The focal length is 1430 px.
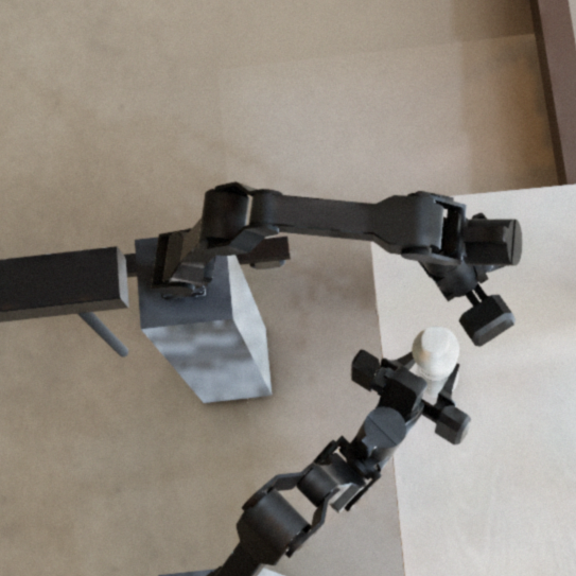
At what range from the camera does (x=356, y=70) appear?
3.072 meters

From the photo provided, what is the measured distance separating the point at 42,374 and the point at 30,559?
0.369m

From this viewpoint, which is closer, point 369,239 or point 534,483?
point 369,239

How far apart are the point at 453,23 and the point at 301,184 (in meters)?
0.489

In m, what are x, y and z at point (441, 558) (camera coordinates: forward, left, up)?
(2.118, -0.225, -0.395)

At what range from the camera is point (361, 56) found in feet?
10.101

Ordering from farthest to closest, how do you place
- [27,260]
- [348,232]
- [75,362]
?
1. [75,362]
2. [348,232]
3. [27,260]

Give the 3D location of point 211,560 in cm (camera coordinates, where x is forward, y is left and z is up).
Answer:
(286.7, 15.0, -53.7)

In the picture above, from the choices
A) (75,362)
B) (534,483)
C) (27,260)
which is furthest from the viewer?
(75,362)

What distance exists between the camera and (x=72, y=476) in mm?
2921

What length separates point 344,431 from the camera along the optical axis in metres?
2.906

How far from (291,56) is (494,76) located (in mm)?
443

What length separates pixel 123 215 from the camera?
3034 mm

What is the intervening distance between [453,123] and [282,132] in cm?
36.6

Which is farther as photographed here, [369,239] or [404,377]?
[404,377]

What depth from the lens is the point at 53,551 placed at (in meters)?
2.891

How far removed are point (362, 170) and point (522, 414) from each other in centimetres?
99.1

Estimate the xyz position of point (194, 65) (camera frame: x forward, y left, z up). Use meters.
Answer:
(3.099, 0.204, 0.485)

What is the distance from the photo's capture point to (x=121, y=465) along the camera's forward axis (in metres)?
2.920

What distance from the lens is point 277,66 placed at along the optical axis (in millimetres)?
3086

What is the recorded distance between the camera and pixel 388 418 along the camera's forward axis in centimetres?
192.4

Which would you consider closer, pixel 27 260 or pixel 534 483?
pixel 27 260

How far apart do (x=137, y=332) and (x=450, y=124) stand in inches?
31.23
